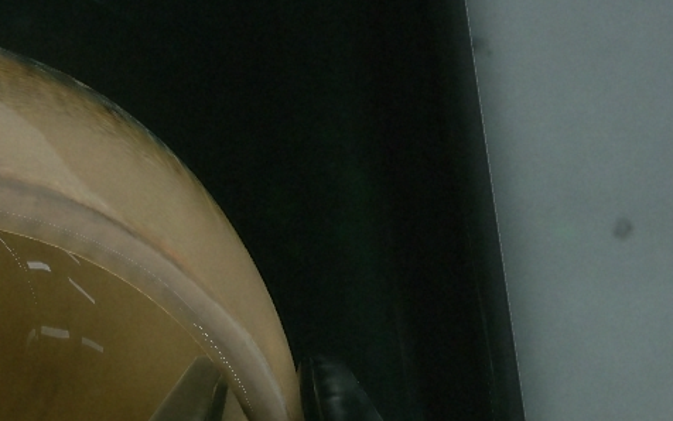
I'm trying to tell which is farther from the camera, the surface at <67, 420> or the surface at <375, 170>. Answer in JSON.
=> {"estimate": "surface at <375, 170>"}
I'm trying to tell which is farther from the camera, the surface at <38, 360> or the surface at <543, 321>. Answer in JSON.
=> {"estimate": "surface at <543, 321>"}
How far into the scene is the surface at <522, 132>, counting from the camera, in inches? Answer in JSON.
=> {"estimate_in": 9.2}
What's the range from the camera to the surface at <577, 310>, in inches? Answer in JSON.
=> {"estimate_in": 9.5}
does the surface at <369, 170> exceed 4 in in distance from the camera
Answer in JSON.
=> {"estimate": true}
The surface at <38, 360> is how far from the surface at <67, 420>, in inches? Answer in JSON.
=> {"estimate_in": 0.4}
